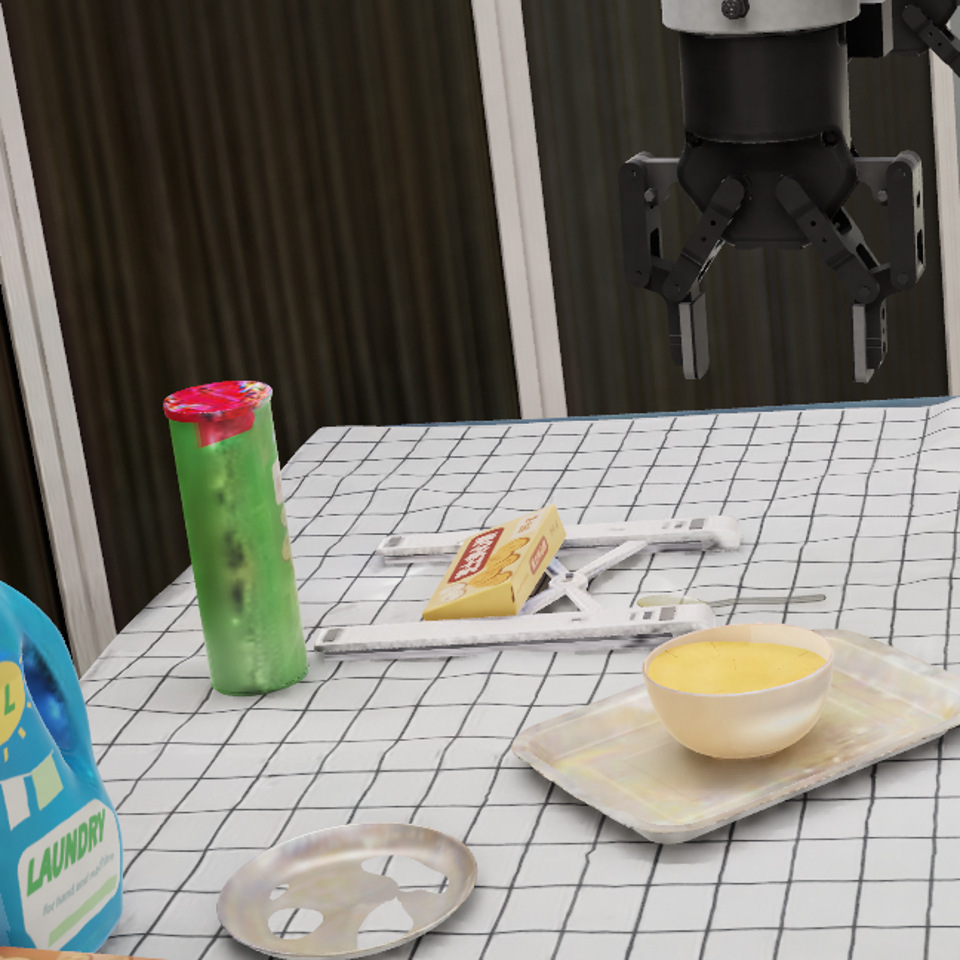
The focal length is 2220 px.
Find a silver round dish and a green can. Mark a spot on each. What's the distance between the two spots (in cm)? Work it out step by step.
Silver round dish: at (308, 864), depth: about 124.9 cm
Green can: at (242, 631), depth: about 147.6 cm
Difference across the image: about 14.3 cm
Depth difference = 147.6 - 124.9 = 22.7 cm
Total distance = sqrt(difference across the image^2 + depth difference^2) = sqrt(14.3^2 + 22.7^2) = 26.8 cm
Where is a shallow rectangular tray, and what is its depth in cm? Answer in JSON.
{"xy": [923, 701], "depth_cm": 138.1}
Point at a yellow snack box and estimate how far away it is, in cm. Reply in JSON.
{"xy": [501, 563], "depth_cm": 157.7}
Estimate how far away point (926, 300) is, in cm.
251.5
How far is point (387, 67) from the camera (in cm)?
211.3
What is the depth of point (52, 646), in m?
1.169
